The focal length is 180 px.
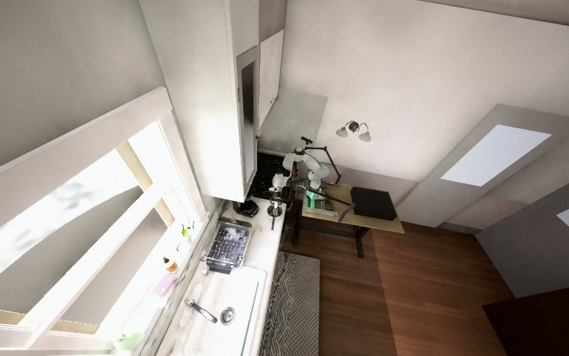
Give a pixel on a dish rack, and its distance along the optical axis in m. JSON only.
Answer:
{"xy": [227, 257], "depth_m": 1.471}

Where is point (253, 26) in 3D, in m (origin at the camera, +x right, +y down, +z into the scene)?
(-0.144, -0.710, 0.826)

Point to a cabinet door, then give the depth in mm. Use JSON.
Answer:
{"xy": [244, 58], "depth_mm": 781}

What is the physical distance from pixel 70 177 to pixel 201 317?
1.284 m

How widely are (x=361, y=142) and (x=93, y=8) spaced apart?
2.305 metres

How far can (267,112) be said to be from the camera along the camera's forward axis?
1540 mm

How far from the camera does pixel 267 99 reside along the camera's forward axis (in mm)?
1436

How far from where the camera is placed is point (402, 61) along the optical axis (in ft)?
5.287

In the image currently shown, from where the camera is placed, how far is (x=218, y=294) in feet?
4.774

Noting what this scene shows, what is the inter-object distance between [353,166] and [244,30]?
2.167 meters

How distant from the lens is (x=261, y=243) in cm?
161.2

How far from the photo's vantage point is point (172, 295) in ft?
3.917

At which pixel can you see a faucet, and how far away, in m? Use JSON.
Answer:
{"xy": [195, 295], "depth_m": 1.265}

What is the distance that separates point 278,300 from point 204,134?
2.053 m

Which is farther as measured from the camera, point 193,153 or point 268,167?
point 268,167

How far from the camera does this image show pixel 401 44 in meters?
1.535

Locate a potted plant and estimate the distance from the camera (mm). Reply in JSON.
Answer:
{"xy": [184, 240], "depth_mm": 1183}

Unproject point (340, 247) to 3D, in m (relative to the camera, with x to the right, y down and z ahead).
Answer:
(0.839, 1.039, 2.641)

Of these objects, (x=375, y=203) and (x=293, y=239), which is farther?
(x=293, y=239)

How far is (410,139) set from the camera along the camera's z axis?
211.0 centimetres

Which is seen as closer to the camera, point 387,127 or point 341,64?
point 341,64
